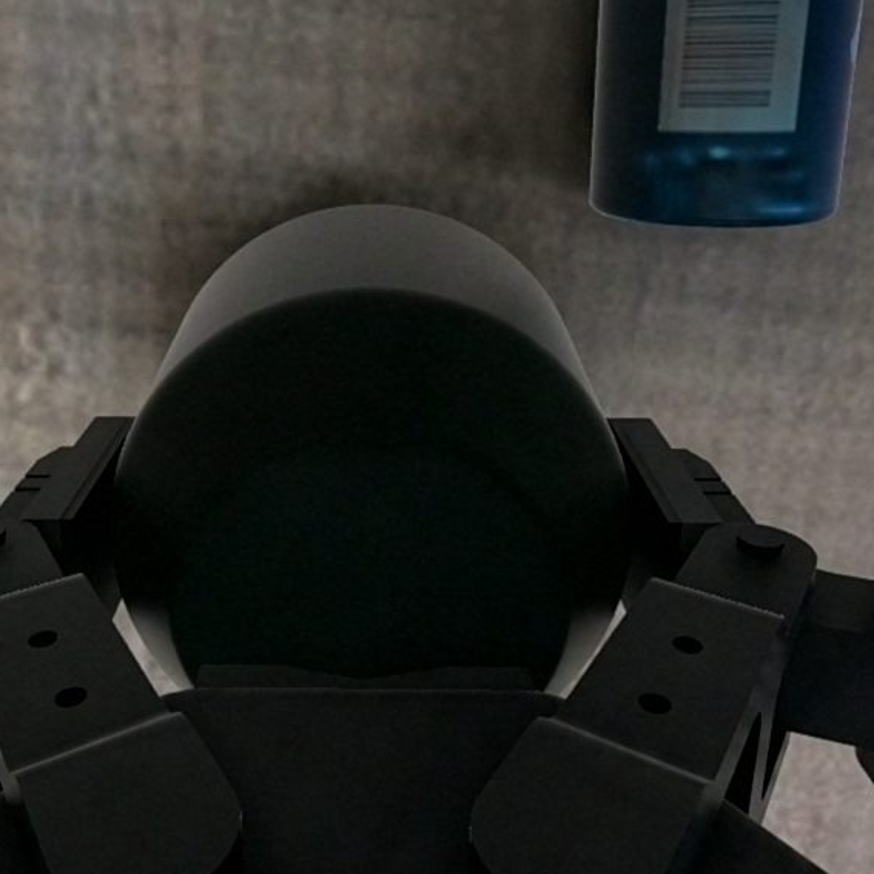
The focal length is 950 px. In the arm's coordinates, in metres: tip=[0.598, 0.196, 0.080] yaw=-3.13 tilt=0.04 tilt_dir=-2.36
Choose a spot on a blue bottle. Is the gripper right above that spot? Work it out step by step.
Blue bottle: pixel (722, 130)
Where the gripper would land: (367, 383)
Error right in the image ~ 0.054 m
Error up in the image ~ 0.053 m
Image right, in the arm's axes = (cos(yaw), sin(yaw)) = (cos(-3.13), sin(-3.13)) = (-1.000, -0.012)
Image up, in the arm's axes = (-sin(yaw), cos(yaw)) = (0.012, -1.000)
Move = error right * image right + error up * image up = 0.054 * (-1.000, -0.012) + 0.053 * (0.012, -1.000) = (-0.053, -0.054) m
Goal = tip + move = (0.598, 0.196) + (-0.053, -0.054) = (0.545, 0.142) m
Distance to move = sqrt((-0.053)**2 + (-0.054)**2) = 0.076 m
Lined up (within 0.02 m)? 0.076 >= 0.02, so no
